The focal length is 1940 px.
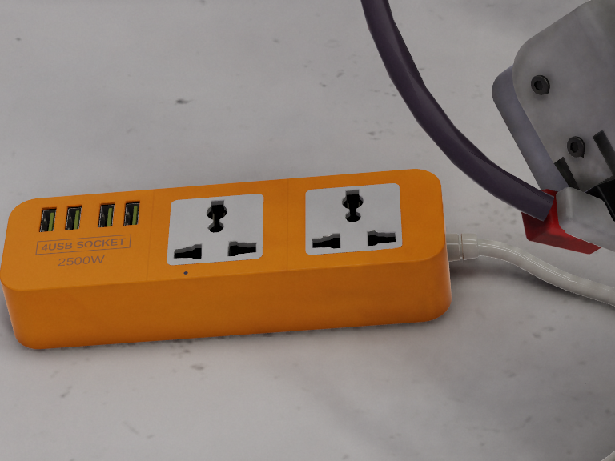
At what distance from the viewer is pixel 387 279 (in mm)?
688

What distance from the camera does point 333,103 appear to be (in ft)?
2.620

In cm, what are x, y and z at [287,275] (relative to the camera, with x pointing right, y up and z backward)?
(-0.7, -1.6, -68.6)

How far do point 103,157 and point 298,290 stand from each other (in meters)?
0.136

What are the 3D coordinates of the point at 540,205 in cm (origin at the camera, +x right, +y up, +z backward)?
(5.9, 0.6, -49.4)

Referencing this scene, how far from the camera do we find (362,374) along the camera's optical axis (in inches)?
27.06

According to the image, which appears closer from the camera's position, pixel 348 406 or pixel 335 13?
pixel 348 406

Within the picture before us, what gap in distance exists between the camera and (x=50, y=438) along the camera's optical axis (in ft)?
2.233

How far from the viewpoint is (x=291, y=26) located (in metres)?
0.840

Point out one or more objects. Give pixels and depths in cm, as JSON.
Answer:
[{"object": "orange power strip", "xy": [276, 255], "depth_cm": 69.1}]

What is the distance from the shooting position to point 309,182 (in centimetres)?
71.8

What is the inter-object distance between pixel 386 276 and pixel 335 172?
9.2 cm

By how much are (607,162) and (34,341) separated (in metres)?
0.270

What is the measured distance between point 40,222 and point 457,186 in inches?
6.39

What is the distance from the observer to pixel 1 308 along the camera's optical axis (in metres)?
0.731

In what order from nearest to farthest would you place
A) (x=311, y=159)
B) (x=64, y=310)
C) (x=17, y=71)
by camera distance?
(x=64, y=310), (x=311, y=159), (x=17, y=71)

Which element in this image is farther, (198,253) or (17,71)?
(17,71)

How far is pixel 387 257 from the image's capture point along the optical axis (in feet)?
2.245
